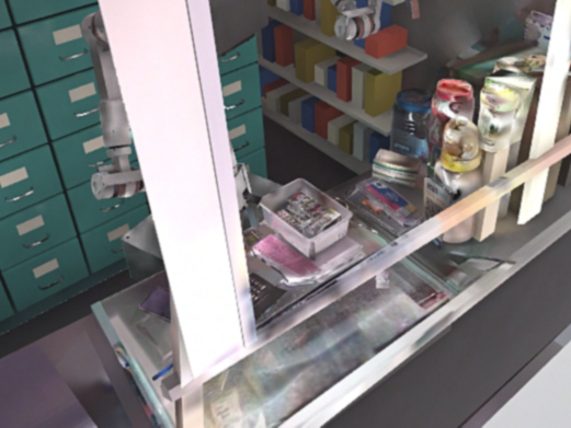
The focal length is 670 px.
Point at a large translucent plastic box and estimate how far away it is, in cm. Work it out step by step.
Pixel: (286, 230)
Opposite edges: (274, 190), (337, 240)
Size in pixels = √((337 - 274)² + (240 - 190)²) = 80 px
Actual size ≈ 23.4 cm
Distance = focal length · actual size / size in pixels = 670 · 23.4 / 80 = 196.0 cm
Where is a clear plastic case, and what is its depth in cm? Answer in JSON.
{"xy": [390, 224], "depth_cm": 191.5}
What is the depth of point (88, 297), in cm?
269.1
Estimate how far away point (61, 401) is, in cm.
118.7
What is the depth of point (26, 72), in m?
2.158
